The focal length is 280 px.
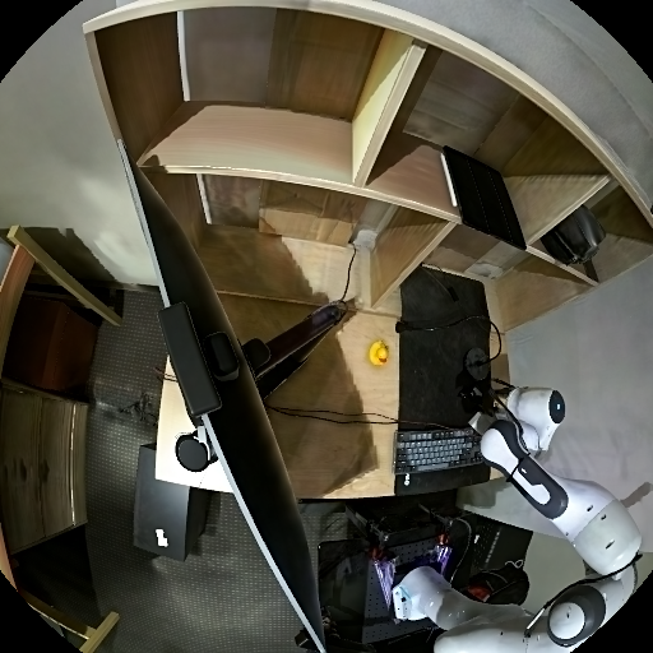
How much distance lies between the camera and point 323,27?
11.38 inches

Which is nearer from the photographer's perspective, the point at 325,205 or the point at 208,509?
the point at 325,205

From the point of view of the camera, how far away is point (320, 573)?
629 mm

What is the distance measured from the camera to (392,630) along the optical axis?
559 mm

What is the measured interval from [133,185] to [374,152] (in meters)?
0.330

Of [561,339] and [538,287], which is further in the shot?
[561,339]

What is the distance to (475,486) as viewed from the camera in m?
1.361

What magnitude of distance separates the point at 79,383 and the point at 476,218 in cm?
194.0

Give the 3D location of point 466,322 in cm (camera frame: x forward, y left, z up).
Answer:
(94.7, -51.4, 1.6)

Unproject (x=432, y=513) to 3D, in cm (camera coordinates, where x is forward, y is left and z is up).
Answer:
(82.6, -39.3, -69.0)

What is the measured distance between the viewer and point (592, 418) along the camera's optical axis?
29.12 inches

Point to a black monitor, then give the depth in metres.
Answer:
[228,398], 0.250 metres

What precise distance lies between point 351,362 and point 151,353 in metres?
1.231

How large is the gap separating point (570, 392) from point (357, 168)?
1.261 metres

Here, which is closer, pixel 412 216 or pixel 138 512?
pixel 412 216

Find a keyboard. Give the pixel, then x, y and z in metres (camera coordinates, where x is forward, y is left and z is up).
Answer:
(447, 447), at (0.773, -0.379, -0.379)

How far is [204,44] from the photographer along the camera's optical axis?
1.070 feet

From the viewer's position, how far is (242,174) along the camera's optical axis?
0.393 m

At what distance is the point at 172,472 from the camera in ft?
2.052

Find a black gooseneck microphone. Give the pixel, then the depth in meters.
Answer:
[475,362], 0.902 meters
